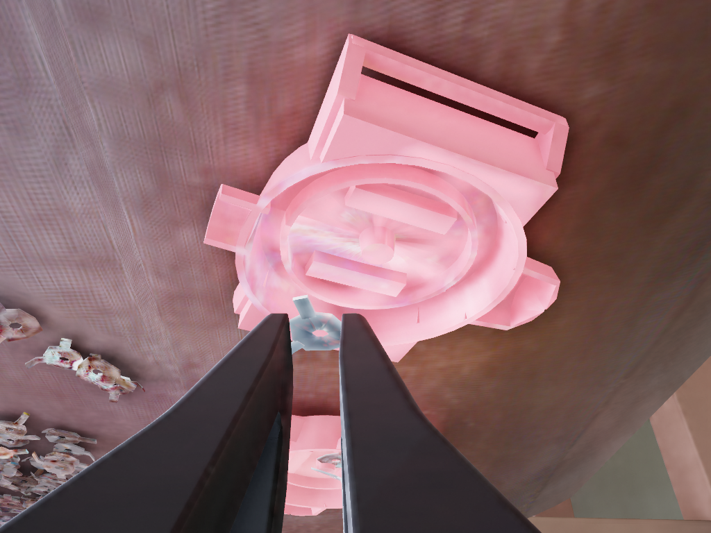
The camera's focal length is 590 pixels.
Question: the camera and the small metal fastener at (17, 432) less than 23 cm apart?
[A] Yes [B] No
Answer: A

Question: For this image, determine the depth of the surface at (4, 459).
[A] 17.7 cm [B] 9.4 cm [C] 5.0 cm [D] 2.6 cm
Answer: A

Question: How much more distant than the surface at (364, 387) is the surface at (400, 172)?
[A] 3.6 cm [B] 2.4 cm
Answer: B

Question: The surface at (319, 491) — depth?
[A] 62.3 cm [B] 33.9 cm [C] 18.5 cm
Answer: C

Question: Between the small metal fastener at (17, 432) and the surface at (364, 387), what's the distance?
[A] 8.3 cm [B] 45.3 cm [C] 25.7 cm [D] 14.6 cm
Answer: D

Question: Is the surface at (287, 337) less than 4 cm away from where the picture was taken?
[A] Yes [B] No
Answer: B

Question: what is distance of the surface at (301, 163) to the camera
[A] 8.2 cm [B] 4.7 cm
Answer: A

